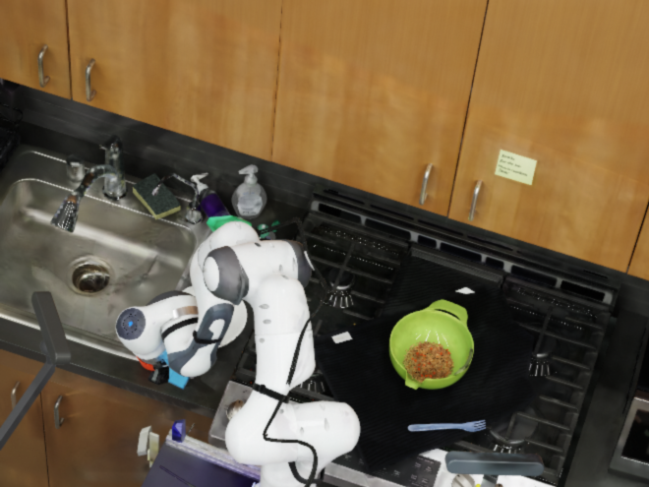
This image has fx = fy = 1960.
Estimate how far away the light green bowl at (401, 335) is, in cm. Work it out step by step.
Physical span: about 19.2 cm
Opposite edges: (393, 366), (468, 330)
Span in pixels = sqrt((468 - 393)^2 + (366 - 330)^2) = 83 px
Depth = focal length * physical span / span in pixels = 1960 * 19.2 / 83 = 453.4 cm
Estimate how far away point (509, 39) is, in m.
3.640
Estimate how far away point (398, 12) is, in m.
3.680
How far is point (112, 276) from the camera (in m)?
4.712
